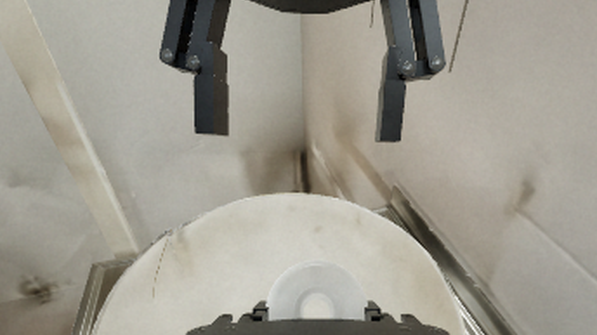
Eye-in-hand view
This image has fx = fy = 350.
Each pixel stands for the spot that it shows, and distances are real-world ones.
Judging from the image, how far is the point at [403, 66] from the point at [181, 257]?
Approximately 232 millimeters

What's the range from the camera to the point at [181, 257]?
Approximately 281 millimeters

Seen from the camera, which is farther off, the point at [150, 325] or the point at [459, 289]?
The point at [459, 289]

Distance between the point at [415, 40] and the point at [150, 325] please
Approximately 263 millimeters

